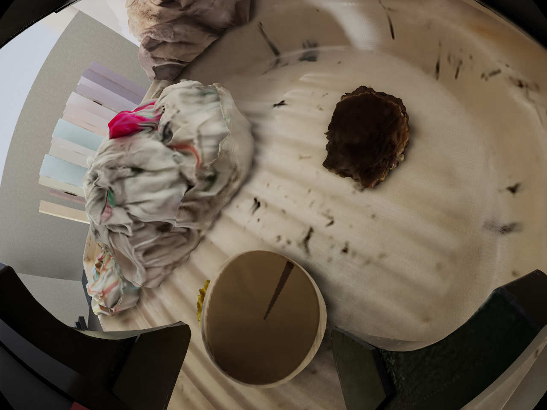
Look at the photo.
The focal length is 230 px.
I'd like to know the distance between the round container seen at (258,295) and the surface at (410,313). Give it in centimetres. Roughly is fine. 10 centimetres.
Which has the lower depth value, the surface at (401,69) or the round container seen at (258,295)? The round container seen at (258,295).
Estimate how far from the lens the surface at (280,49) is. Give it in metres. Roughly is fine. 0.27 metres.
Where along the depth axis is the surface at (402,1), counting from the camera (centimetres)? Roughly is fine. 12 centimetres.
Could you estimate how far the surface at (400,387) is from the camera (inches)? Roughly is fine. 2 inches.
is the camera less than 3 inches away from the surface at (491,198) No.
